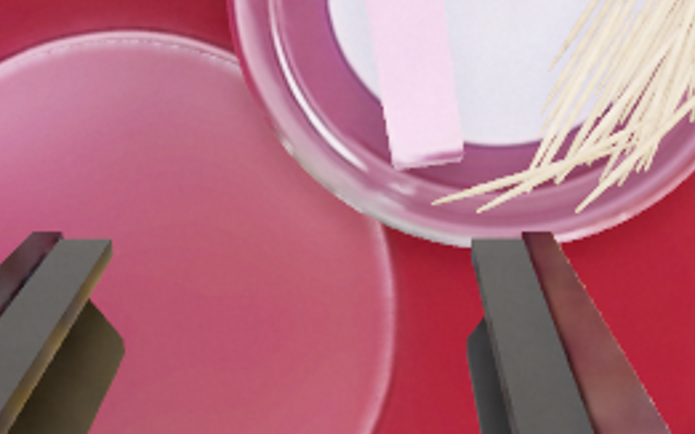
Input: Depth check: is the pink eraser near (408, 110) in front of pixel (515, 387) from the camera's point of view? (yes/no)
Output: no
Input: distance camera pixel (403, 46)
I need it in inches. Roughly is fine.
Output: I'd estimate 9in.
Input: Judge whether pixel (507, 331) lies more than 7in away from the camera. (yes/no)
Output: no
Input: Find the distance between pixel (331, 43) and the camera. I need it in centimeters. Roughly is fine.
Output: The camera is 24cm from pixel (331, 43).
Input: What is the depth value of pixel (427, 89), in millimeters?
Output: Estimated at 228mm.
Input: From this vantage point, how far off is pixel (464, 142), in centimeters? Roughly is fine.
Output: Roughly 24cm from the viewpoint.
